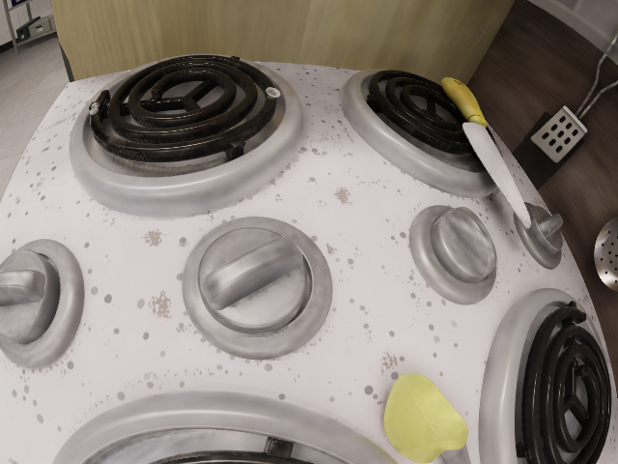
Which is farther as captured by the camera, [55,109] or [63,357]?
[55,109]

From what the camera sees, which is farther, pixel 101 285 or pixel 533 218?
pixel 533 218

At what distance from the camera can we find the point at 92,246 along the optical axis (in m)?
0.09

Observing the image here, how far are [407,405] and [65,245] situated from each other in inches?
5.74

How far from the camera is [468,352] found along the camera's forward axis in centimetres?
9.8

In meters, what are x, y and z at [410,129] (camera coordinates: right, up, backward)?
(0.059, 0.059, -0.146)

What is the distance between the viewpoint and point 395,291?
0.11 meters

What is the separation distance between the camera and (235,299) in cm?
7.9

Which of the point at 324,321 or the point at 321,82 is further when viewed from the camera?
the point at 321,82

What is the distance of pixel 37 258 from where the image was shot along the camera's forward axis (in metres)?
0.07

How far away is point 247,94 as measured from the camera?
0.13m

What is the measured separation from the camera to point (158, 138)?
0.337 feet

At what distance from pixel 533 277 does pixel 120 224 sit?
0.718 ft

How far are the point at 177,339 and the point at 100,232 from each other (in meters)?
0.06

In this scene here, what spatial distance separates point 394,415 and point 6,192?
0.21 metres

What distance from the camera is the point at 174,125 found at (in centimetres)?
11.0

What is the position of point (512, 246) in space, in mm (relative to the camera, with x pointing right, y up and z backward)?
(124, -9, -138)
